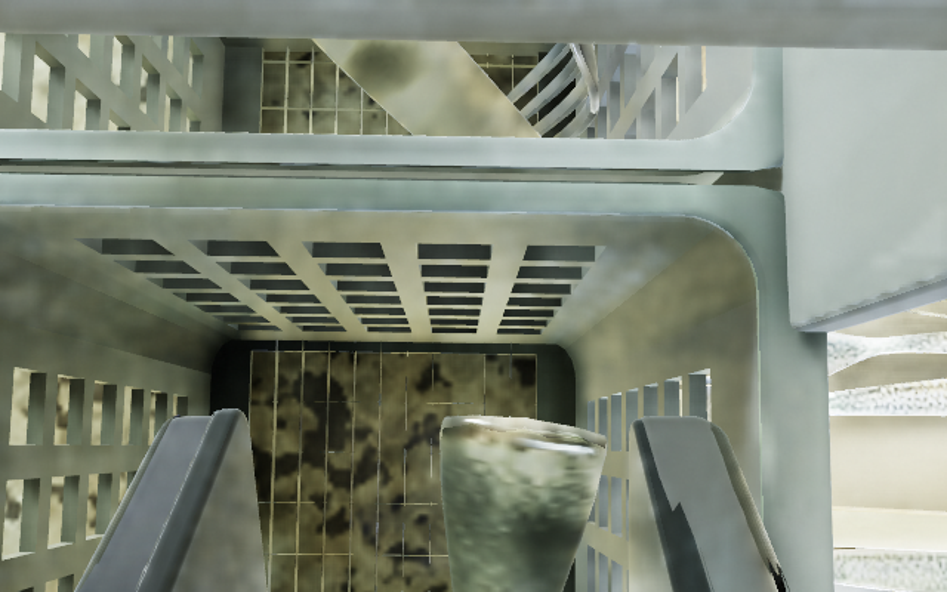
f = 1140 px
[INFO] TCP vertical move in camera frame for point [345, 527]: Down.
[INFO] point [927, 350] lateral position vs fingertips: 145 mm right.
[INFO] fingertips to point [305, 314]: 108 mm.
[INFO] forward TCP travel left to point [345, 527]: 128 mm.
[INFO] point [345, 527] lateral side vs the fingertips: Left.
